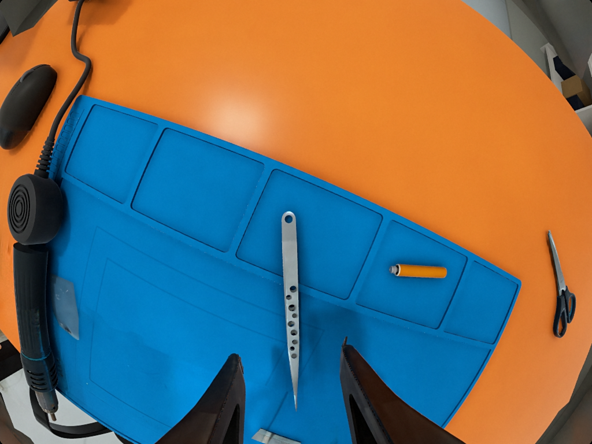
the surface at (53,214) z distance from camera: 5.2 inches.
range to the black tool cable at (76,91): 5.5 inches.
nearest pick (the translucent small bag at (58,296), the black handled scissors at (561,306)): The translucent small bag.
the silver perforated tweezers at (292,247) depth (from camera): 6.1 inches.
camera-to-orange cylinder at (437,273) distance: 6.2 inches.
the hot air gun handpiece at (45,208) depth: 4.8 inches.
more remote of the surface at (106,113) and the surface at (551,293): The surface at (551,293).
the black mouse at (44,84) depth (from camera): 5.2 inches.
